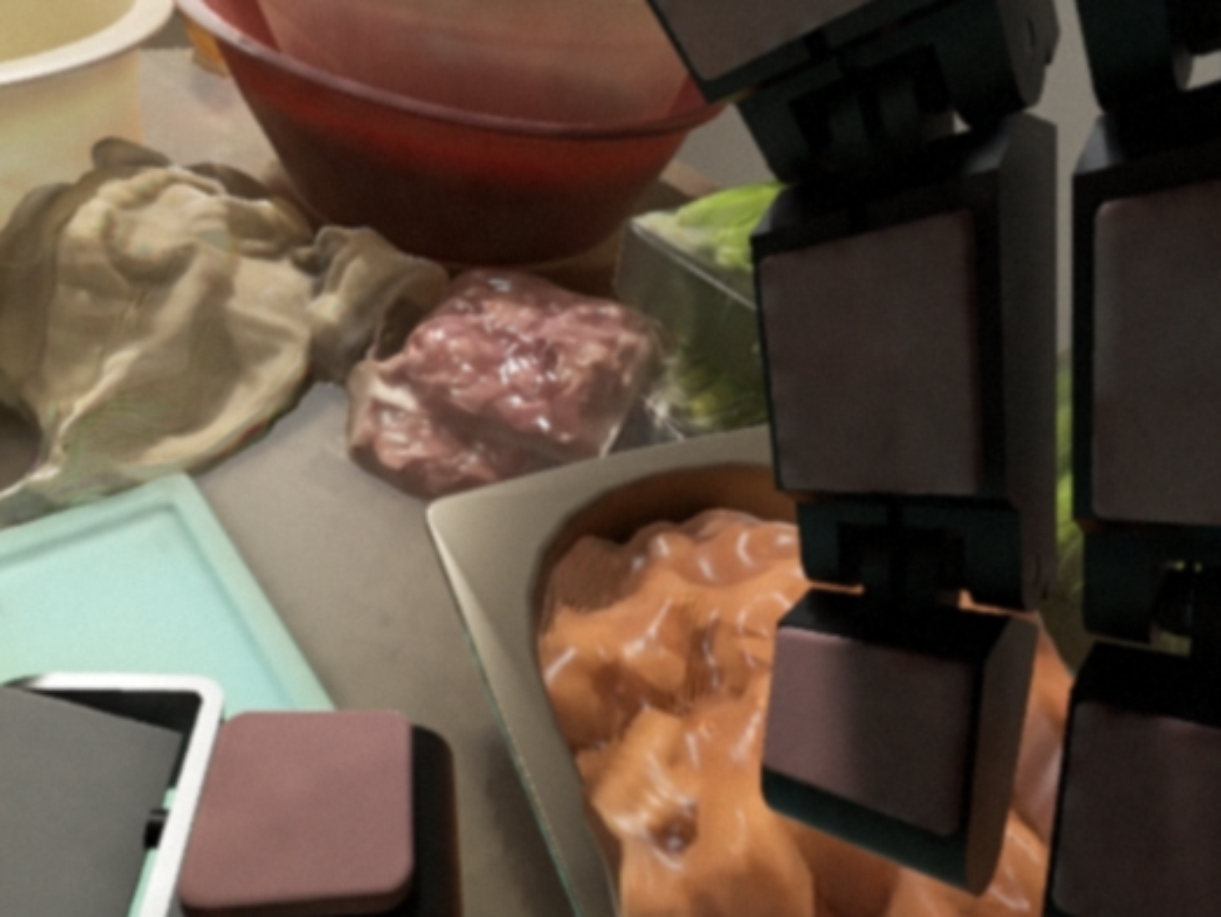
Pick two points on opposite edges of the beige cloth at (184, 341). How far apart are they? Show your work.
True size ≈ 12.7 cm
Edges: (82, 173), (248, 446)
Size in pixels = √((248 - 82)² + (446 - 173)²) = 320 px
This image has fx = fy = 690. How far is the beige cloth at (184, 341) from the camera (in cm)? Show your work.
Distance = focal length · true size / size in pixels = 690 · 12.7 / 320 = 27.4 cm
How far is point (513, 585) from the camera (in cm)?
20.1
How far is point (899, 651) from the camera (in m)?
0.080
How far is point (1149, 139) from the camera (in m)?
0.061
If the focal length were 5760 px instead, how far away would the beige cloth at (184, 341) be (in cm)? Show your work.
Distance = focal length · true size / size in pixels = 5760 · 12.7 / 320 = 228.6 cm
